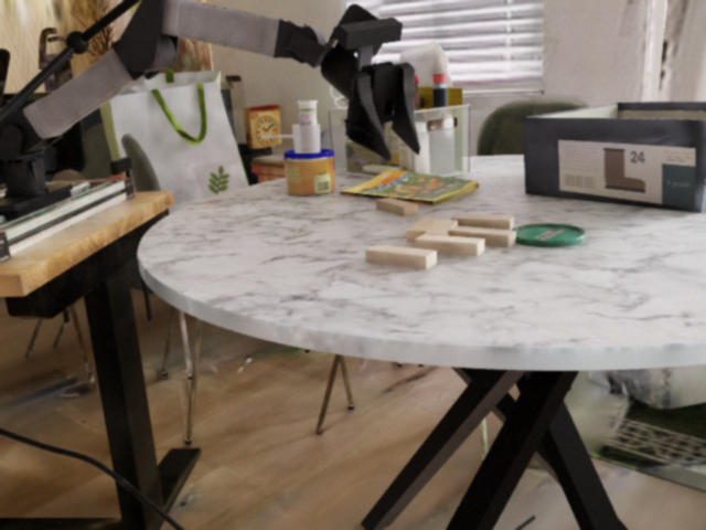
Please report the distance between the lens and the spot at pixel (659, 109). Roughly 118.8 cm.
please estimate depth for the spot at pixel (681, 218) Roughly 86.8 cm.
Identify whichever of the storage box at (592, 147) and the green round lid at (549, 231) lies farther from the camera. The storage box.
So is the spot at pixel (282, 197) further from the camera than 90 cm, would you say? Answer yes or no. Yes.
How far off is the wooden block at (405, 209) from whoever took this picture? Roughly 96.2 cm.
